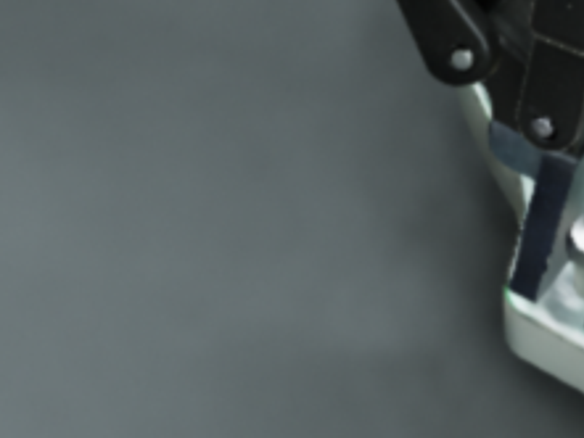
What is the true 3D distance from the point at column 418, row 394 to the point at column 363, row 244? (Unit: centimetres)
3.7 cm
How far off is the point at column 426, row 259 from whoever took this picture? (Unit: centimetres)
48.7 cm
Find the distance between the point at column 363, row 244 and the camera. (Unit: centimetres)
49.0 cm
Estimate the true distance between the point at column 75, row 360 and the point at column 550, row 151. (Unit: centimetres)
12.2 cm
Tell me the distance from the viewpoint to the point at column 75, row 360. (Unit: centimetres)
48.4 cm
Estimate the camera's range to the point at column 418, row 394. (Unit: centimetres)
47.3 cm
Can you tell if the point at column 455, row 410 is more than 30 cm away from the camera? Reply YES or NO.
YES
